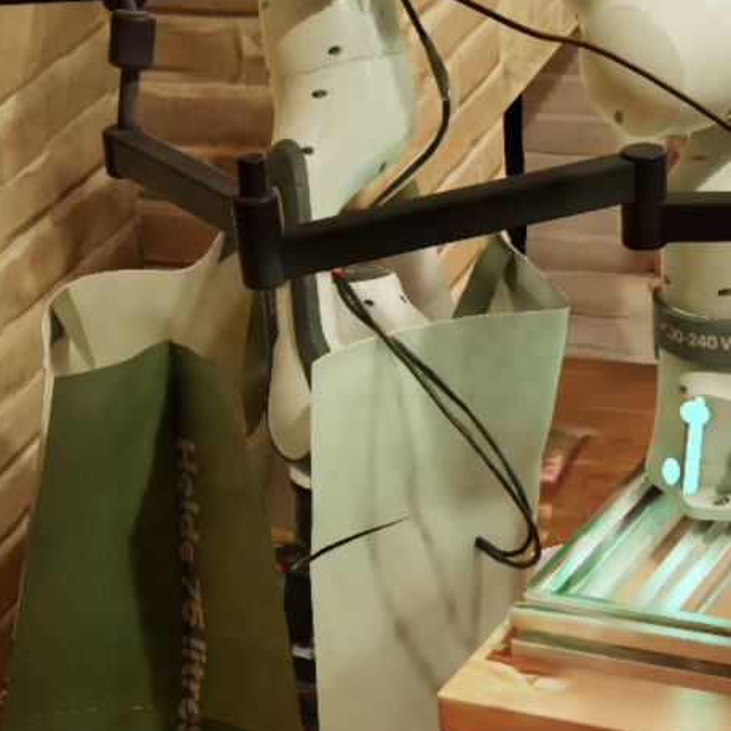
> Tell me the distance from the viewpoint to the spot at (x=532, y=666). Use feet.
Approximately 5.9 feet.
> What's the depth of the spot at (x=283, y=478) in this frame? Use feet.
Approximately 8.1 feet.
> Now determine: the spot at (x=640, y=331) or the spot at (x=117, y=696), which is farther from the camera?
The spot at (x=640, y=331).
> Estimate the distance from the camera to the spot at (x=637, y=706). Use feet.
Approximately 5.7 feet.
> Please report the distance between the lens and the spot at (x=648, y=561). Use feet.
Approximately 6.3 feet.
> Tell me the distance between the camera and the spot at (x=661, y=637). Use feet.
Approximately 5.7 feet.
